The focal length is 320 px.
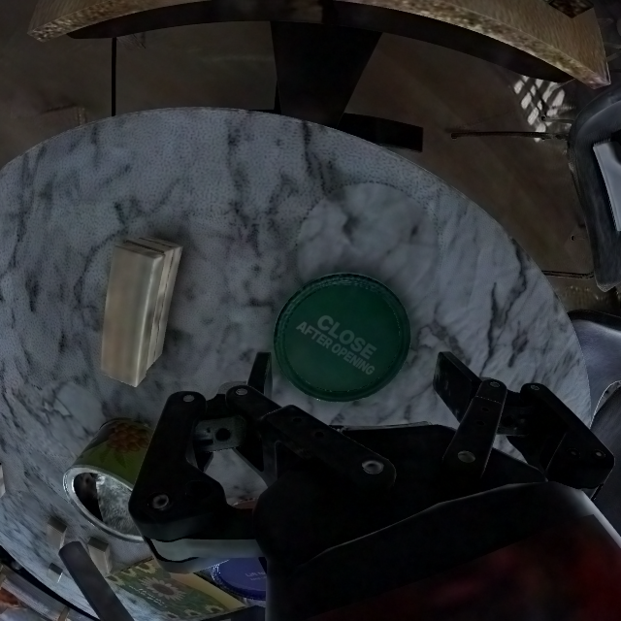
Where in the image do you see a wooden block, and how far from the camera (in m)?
(172, 279), 0.182 m

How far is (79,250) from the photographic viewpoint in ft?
0.59

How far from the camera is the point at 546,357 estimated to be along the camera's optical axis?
0.22m

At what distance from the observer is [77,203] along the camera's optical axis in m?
0.17

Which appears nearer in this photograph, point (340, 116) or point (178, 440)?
point (178, 440)

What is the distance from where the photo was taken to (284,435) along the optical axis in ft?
0.27

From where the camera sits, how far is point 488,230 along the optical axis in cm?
18.9

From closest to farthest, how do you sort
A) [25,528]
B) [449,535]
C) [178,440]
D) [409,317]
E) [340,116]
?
[449,535] → [178,440] → [409,317] → [25,528] → [340,116]

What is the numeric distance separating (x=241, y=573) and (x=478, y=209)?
1.034 ft

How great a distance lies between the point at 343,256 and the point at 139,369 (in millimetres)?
135

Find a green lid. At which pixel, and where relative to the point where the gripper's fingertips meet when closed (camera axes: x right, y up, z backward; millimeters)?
(329,349), offset (-11, 1, -30)

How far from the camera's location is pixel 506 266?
197 millimetres

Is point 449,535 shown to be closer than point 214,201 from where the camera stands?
Yes

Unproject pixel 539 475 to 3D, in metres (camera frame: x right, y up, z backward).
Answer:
(0.064, -0.046, -0.066)

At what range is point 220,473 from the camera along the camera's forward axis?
0.23 meters

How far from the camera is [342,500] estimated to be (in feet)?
0.22

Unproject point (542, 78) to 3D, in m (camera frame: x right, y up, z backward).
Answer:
(0.277, 0.277, -0.241)

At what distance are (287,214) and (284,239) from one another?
0.048 feet

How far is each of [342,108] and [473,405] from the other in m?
0.63
